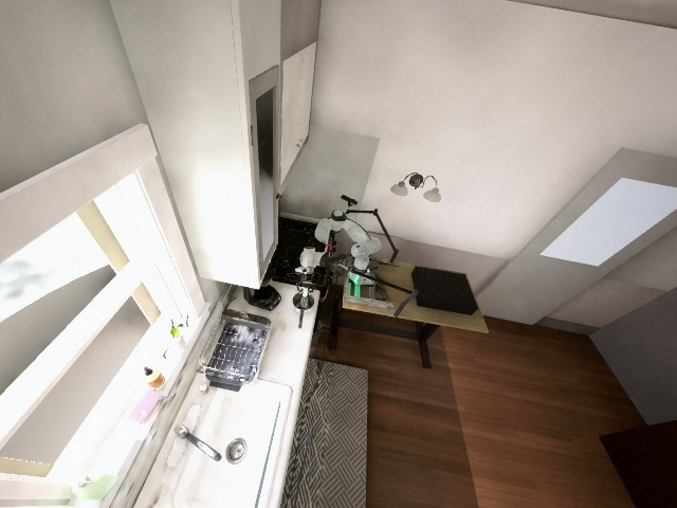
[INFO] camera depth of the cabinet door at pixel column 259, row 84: 0.76 m
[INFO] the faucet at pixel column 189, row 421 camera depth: 1.20 m
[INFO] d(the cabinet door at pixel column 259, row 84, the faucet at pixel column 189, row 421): 1.52 m
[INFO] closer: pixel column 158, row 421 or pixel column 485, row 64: pixel column 158, row 421
